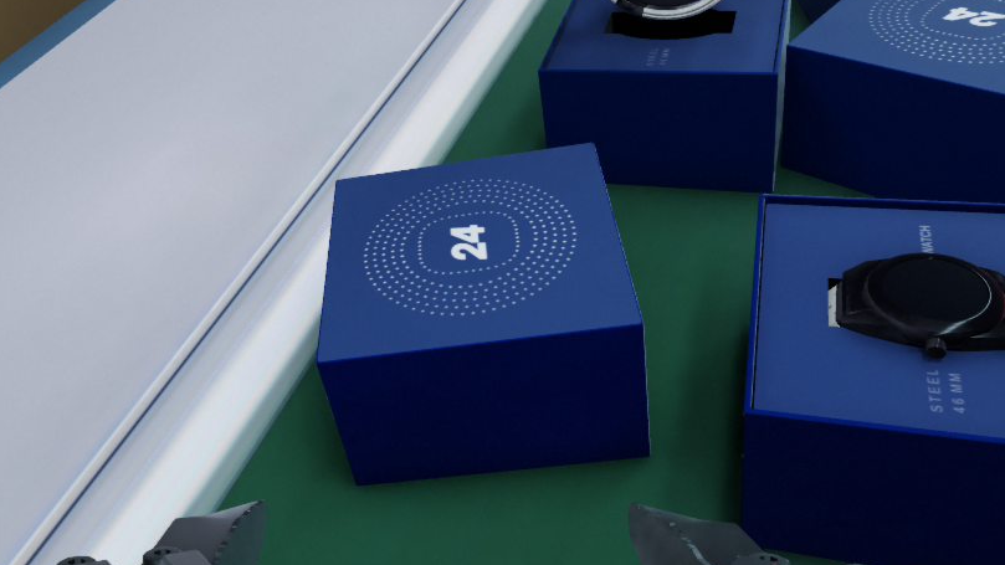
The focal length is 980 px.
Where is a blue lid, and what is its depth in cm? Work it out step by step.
Location: (418, 381)
Edge pixels: (319, 330), (637, 298)
Size in the image = sqrt((637 - 319)**2 + (330 - 298)**2) = 320 px
True size ~ 12.5 cm
Depth = focal length * true size / size in the image = 980 * 12.5 / 320 = 38.3 cm
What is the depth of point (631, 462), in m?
0.41
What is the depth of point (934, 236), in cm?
37.6
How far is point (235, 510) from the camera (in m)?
0.20
